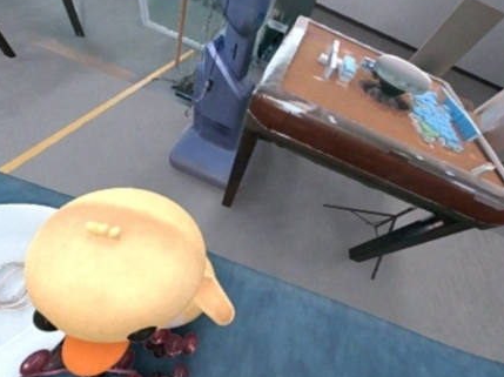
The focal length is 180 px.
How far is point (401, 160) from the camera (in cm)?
56.8
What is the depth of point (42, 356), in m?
0.166
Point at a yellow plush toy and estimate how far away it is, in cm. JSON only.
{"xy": [107, 264], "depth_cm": 6.9}
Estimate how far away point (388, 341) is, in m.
0.276
